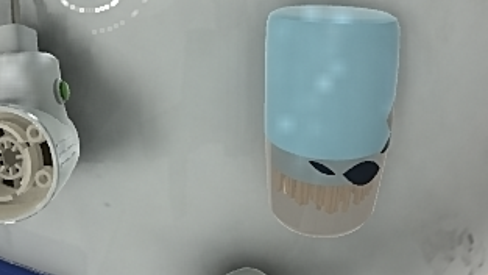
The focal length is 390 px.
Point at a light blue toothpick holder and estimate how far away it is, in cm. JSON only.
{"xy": [332, 61], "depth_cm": 10.5}
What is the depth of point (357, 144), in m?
0.112
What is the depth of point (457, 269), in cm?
19.0
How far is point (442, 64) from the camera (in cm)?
15.2
